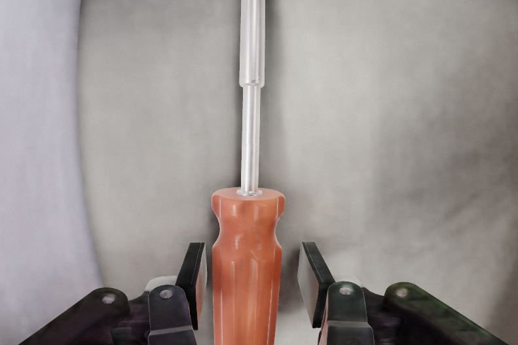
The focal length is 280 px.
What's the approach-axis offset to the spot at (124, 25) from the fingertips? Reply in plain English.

Counting only the direction the gripper points, the spot at (124, 25) is ahead of the jaw tips by 0.6 cm.

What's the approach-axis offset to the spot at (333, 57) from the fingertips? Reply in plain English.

Counting only the direction the gripper points, the spot at (333, 57) is ahead of the jaw tips by 0.6 cm.

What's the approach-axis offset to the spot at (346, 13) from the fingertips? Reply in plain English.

Counting only the direction the gripper points, the spot at (346, 13) is ahead of the jaw tips by 0.6 cm.

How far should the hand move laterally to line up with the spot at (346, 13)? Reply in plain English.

The lateral shift required before the jaws line up with the spot at (346, 13) is 4.3 cm to the right.

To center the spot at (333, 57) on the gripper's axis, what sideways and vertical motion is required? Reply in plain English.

Aligning the claw with the spot at (333, 57) in the tool frame takes 3.6 cm to the right and 9.4 cm up.

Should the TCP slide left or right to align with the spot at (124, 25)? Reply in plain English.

For alignment with the spot at (124, 25), the direction of travel is left.

